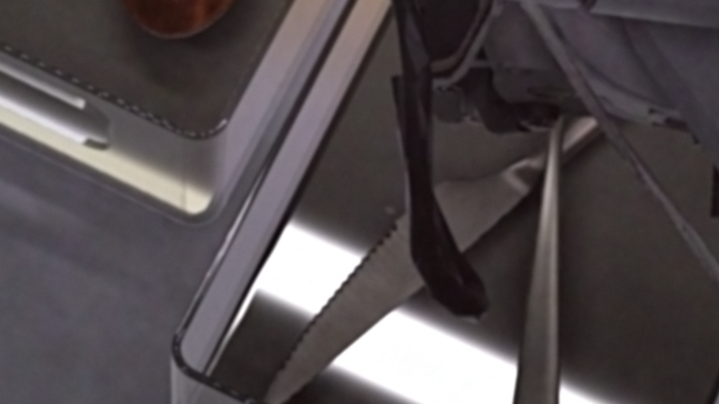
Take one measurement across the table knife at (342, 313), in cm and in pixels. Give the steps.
True span ≈ 1.6 cm
Edge pixels: (327, 299), (365, 334)
Span in pixels = √((365 − 327)² + (334 − 299)²) = 52 px
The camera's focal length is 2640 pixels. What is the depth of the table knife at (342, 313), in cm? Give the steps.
Distance from the camera = focal length × true span ÷ span in pixels = 2640 × 1.6 ÷ 52 = 81.2 cm
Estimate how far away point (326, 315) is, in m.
0.817
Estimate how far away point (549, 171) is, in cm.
83.7
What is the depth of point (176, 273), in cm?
83.3
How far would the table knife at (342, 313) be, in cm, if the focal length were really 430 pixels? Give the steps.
Distance from the camera = focal length × true span ÷ span in pixels = 430 × 1.6 ÷ 52 = 13.2 cm
